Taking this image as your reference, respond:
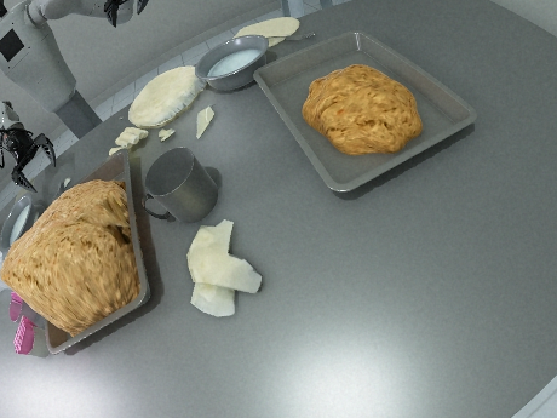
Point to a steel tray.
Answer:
[438,106]

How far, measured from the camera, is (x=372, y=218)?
15.60 inches

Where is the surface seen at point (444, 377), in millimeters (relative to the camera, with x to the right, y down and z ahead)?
(184, 200, 267)

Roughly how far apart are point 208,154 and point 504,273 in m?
0.532

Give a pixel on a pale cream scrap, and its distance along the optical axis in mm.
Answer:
[208,299], 402 mm

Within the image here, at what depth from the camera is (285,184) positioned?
1.537 ft

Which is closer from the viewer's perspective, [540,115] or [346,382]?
[346,382]

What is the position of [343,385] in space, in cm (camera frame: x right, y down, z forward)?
(6.9, 20.9, 30.1)

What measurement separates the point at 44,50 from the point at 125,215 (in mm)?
772

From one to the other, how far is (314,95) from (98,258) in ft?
1.504

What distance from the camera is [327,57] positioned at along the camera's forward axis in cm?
60.4

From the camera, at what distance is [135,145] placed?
659 mm

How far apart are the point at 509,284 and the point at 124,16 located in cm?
132.4

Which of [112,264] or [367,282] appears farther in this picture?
[112,264]

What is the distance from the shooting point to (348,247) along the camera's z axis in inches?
15.21

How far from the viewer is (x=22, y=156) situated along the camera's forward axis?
595mm

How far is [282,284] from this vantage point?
388 millimetres

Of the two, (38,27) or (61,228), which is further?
(38,27)

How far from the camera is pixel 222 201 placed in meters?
0.489
